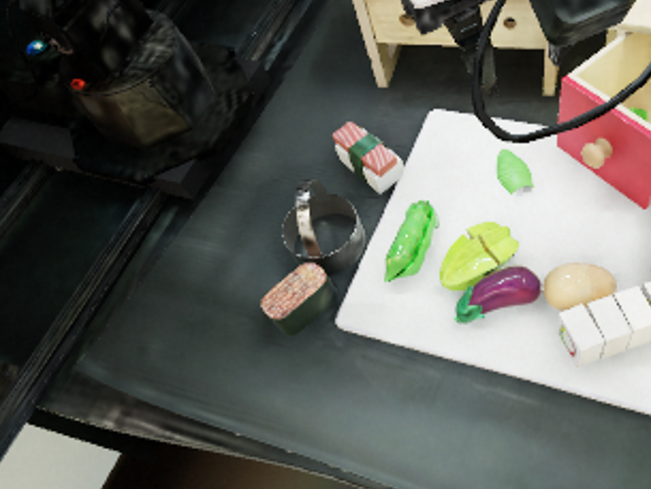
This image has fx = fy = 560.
Looking at this photo, what's the depth of the beige potato toy @ (558,287)? Tell me briefly. -> I'd estimate 42.5 cm.
is the camera less than 30 cm away from the spot at (524,308) -> No.
Where along the depth axis is the spot at (630,344), counting from the camera? Tell me briefly. -> The spot at (630,344) sits about 41.1 cm away.
How much distance separates the camera from the spot at (536,133)? Tell me briefly. -> About 27.4 cm.
What's the distance between the beige potato toy @ (558,287) and the spot at (509,391)? Tell me briefly. -> Looks like 9.6 cm.
Depth estimate for the spot at (223,208), please. Tell me briefly. -> It's roughly 64.5 cm from the lens.
I want to know how far the spot at (491,417) is from the camera. Tell me briefly. -> About 43.2 cm from the camera.
Quick one: the spot at (438,35) nearer the lens than the spot at (509,391)? -> No.
